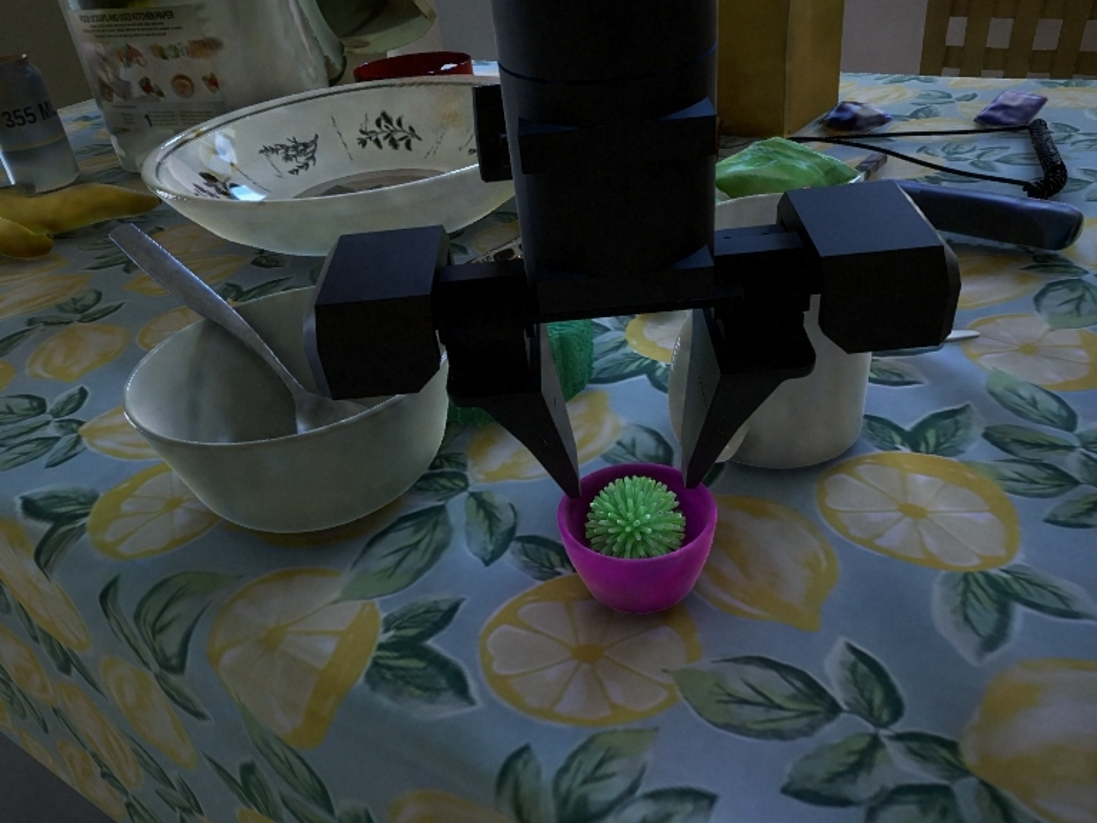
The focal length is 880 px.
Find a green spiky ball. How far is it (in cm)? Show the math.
Pixel: (643, 532)
Endpoints: (588, 517), (685, 517)
Size in the image = 685 − 588 = 97 px
Real size ≈ 3.7 cm
Distance = focal length × real size ÷ size in the image = 880 × 3.7 ÷ 97 = 33.6 cm
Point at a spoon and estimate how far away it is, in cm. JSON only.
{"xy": [167, 266], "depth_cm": 45.0}
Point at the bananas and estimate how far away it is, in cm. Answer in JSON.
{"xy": [69, 206], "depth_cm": 74.4}
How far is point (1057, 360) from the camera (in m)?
0.442
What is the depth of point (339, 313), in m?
0.249
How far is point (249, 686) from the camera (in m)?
0.333
